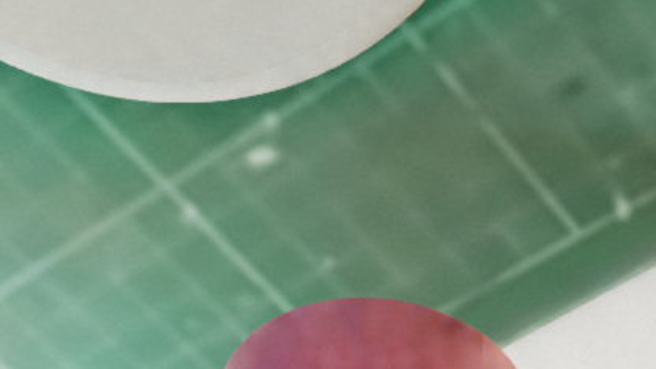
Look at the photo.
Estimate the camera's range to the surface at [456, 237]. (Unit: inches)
11.5

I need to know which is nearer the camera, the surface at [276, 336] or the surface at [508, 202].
surface at [276, 336]

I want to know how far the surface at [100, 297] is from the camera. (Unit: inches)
11.8

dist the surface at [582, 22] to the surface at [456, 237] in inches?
1.8

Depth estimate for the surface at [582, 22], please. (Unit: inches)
10.6

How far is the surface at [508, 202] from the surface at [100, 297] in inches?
2.9

